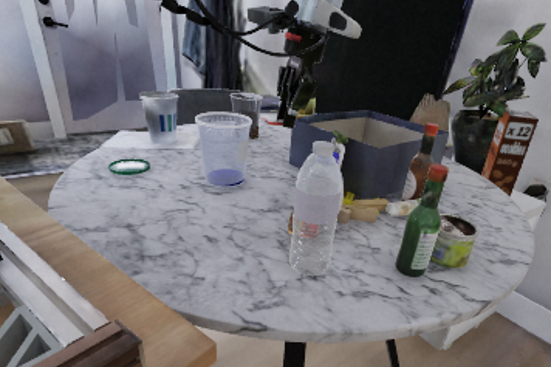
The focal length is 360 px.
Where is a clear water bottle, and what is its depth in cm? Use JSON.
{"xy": [310, 195], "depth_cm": 47.2}
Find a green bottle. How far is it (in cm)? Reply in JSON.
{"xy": [415, 251], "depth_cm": 53.7}
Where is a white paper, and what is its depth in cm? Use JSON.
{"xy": [127, 141], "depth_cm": 97.3}
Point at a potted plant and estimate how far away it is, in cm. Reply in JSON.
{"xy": [482, 123], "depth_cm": 113.4}
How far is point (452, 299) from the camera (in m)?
0.526
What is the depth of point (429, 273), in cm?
57.9
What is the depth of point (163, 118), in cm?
94.4
